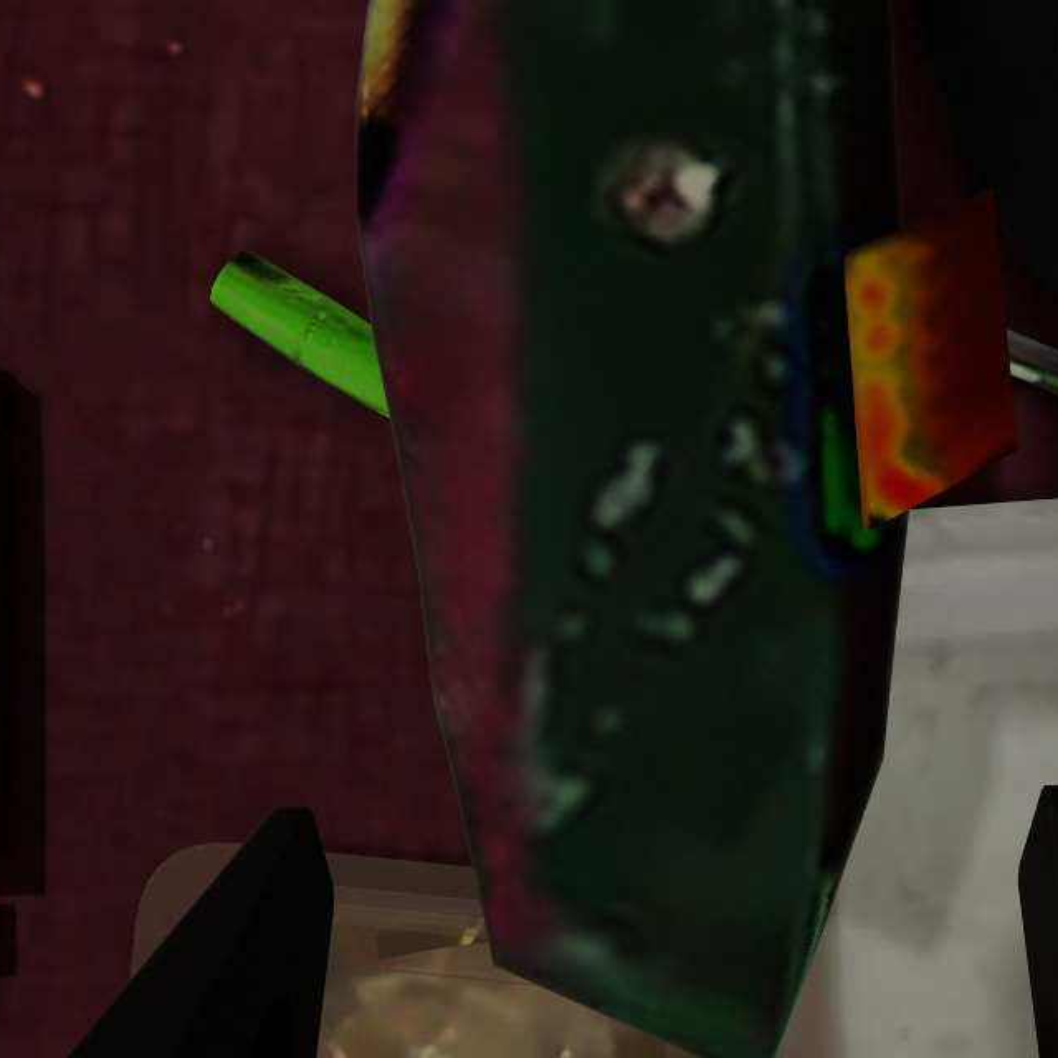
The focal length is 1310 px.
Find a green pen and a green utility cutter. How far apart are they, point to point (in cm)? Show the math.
Green pen: pixel (296, 324), depth ≈ 24.1 cm
Green utility cutter: pixel (632, 412), depth ≈ 11.5 cm
Difference across the image ≈ 7.1 cm
Depth difference = 24.1 - 11.5 = 12.6 cm
Straight-line distance = sqrt(difference across the image^2 + depth difference^2) = sqrt(7.1^2 + 12.6^2) = 14.5 cm
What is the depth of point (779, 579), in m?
0.115
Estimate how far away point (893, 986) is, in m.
0.250
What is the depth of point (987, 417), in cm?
11.3
